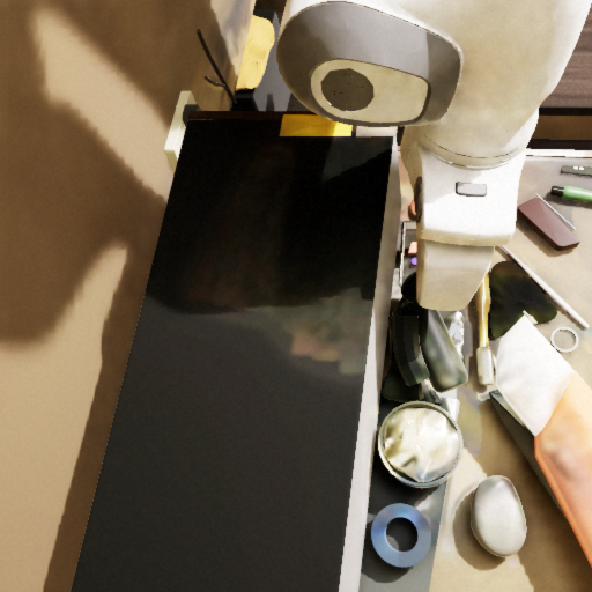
sensor-to-black curved handle @ [405, 377] distance ... 522 mm.
the spot at pixel [246, 478] camera depth ... 432 mm.
larger camera distance the spot at pixel [298, 530] or the black flat scrap @ [509, 281] ... The black flat scrap @ [509, 281].
